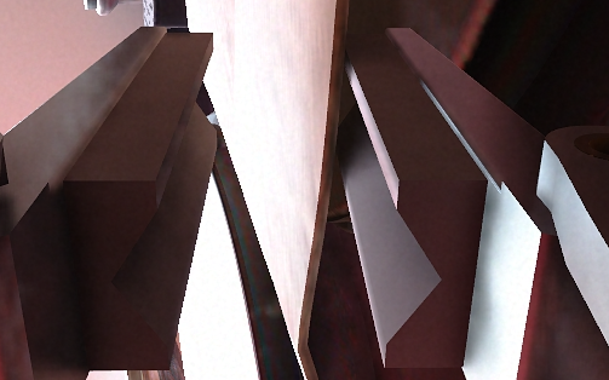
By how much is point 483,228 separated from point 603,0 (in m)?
0.090

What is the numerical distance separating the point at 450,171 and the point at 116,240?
0.029 meters

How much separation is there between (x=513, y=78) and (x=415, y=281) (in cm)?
9.2

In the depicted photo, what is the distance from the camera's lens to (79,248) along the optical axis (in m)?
0.061

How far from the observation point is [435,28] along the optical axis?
14.4 cm

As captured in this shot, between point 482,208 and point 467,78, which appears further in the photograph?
point 467,78

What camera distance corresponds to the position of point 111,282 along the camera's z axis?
0.062 m

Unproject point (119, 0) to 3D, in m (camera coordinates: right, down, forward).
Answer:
(-0.388, -0.397, 1.500)

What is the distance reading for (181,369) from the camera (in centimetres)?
93.3

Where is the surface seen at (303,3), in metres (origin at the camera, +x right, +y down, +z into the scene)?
(0.000, -0.030, 0.114)

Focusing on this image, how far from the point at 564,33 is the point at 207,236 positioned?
349 millimetres

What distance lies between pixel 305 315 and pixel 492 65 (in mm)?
62

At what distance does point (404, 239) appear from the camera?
0.075 m

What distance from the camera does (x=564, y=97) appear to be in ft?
0.481

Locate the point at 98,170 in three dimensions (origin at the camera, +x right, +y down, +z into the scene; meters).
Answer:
(-0.017, -0.002, 0.061)

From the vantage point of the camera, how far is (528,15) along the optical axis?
13.3cm

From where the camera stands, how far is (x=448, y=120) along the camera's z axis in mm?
74

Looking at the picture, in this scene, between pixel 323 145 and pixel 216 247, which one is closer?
pixel 323 145

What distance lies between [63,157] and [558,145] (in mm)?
40

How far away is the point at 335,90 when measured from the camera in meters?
0.100

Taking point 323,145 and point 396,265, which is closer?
point 396,265

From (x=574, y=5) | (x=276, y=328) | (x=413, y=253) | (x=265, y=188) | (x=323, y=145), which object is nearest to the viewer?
(x=413, y=253)

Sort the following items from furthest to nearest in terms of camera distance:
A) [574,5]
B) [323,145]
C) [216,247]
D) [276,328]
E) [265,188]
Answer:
[216,247] > [276,328] > [265,188] > [574,5] > [323,145]
